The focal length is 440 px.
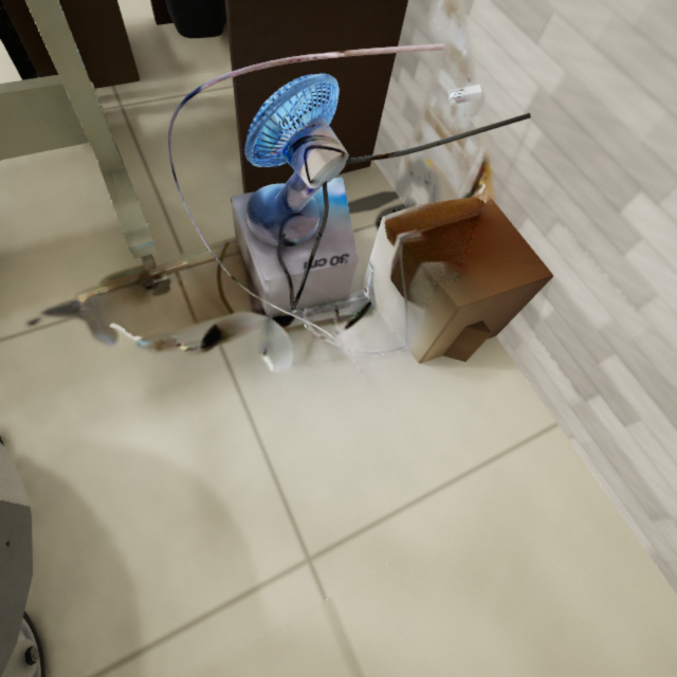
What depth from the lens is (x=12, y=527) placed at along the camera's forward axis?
0.504 metres

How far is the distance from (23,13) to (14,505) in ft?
3.631

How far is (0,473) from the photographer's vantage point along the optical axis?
526 mm

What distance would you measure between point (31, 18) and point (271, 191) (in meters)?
0.754

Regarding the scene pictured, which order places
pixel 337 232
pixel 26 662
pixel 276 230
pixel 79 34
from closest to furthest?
pixel 26 662, pixel 276 230, pixel 337 232, pixel 79 34

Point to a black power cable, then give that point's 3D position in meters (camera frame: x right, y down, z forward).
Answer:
[408, 150], at (0.115, -0.307, 0.711)

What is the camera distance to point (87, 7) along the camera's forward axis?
1.039 meters

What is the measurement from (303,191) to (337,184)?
214 millimetres

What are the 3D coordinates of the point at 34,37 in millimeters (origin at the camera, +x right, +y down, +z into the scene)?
(-727, -720, 1041)

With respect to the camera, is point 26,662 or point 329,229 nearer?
point 26,662

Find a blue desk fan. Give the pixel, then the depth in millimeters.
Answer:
(305, 148), 684 millimeters

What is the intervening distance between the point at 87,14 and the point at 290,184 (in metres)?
0.776

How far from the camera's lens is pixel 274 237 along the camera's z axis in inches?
32.93

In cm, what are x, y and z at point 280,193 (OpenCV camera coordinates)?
(-10.8, -27.2, 81.3)

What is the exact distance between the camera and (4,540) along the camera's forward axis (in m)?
0.484

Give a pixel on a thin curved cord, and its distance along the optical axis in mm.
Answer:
[176,113], 569 mm

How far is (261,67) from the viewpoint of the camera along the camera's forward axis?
0.541 meters

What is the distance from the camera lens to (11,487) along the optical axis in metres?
0.533

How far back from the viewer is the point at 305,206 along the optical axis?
853 millimetres

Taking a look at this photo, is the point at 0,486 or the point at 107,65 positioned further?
the point at 107,65
